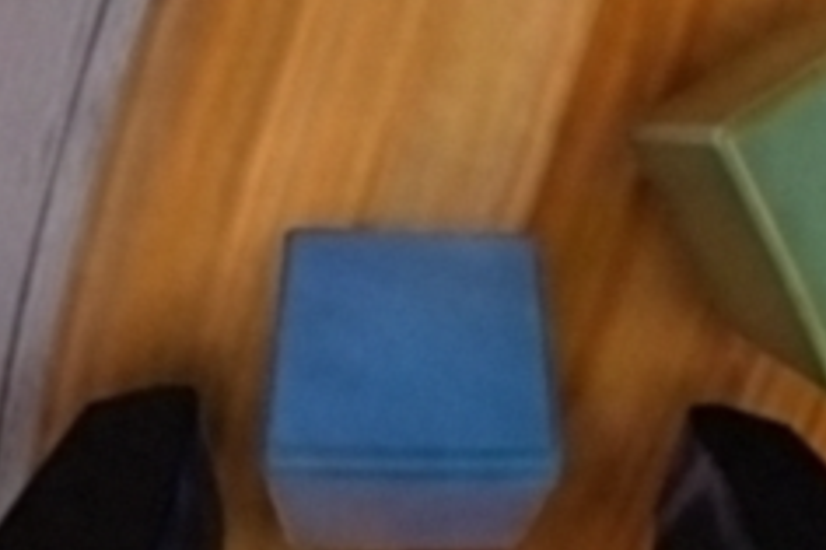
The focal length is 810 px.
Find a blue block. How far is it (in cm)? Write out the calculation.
Location: (397, 387)
Endpoints: (266, 388), (555, 388)
Size in the image = 555 - 266 = 289 px
Actual size: about 2.9 cm
Depth = focal length * actual size / size in the image = 810 * 2.9 / 289 = 8.1 cm
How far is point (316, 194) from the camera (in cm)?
9.3
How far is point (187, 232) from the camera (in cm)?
9.4
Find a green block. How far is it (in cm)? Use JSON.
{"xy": [810, 183], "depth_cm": 6.3}
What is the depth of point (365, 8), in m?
0.091
